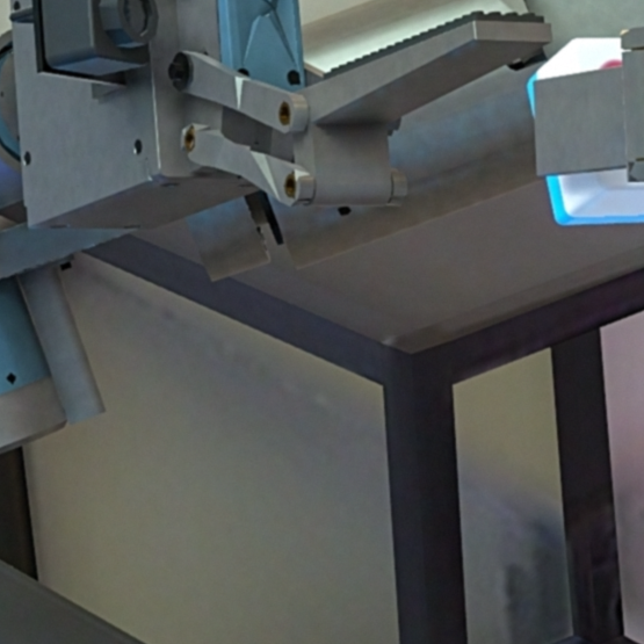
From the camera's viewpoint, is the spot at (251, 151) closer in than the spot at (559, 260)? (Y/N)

Y.

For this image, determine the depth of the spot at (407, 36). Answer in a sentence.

The camera is 1.26 m from the spot at (407, 36).

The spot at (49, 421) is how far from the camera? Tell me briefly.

About 1.28 m.

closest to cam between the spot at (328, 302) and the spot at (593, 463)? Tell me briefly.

Should be the spot at (328, 302).

